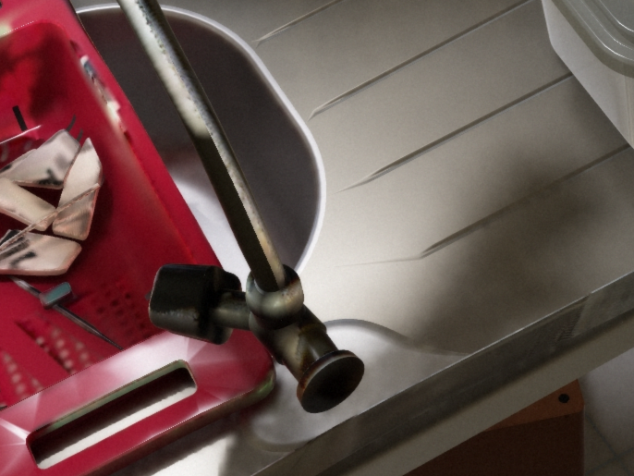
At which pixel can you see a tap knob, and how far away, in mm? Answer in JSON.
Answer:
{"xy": [174, 299], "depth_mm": 814}

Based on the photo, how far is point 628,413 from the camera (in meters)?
1.954

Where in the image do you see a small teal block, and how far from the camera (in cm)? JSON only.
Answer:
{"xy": [64, 292], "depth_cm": 103.2}

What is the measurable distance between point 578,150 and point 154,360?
0.303 metres

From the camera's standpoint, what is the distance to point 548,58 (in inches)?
40.48

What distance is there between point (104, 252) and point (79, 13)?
0.627ft

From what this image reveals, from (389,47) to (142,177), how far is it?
196mm

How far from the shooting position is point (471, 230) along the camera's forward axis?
95.3 cm

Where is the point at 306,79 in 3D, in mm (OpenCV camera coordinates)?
(-7, -110, 1049)

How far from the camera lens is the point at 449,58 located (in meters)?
1.041

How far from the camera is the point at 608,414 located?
1.958 m

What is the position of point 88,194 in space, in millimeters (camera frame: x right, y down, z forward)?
(-158, -30, 1050)

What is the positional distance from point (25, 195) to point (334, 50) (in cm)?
23.7

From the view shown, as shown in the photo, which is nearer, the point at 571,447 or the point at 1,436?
the point at 1,436

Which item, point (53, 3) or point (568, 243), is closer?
point (568, 243)

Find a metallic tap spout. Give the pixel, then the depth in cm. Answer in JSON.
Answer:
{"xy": [181, 73], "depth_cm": 71.1}

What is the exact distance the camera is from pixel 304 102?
1037mm

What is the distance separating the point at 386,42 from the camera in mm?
1059

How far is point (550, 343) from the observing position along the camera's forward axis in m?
0.875
